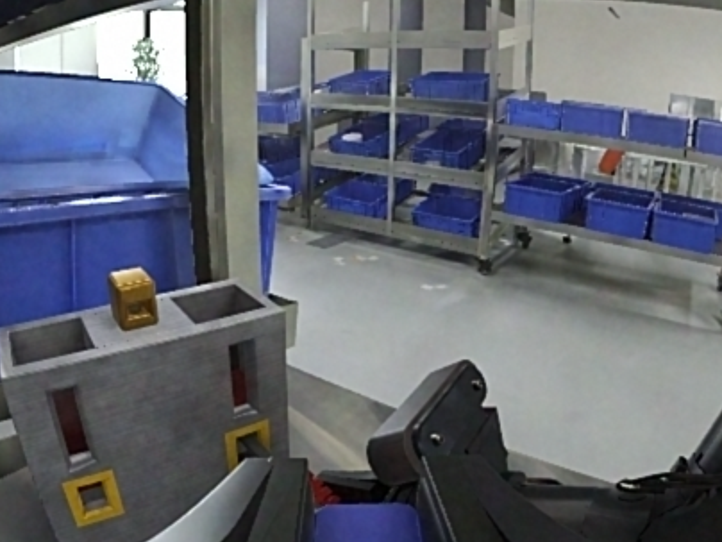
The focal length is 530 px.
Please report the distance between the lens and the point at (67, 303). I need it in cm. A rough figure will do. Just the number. 48
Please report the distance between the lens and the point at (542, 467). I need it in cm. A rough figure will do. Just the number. 41
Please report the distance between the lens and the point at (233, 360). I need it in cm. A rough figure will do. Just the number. 37
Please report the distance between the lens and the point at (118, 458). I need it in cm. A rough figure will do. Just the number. 28
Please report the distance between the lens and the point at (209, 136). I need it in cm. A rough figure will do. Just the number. 48
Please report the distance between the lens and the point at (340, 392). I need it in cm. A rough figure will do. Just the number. 51
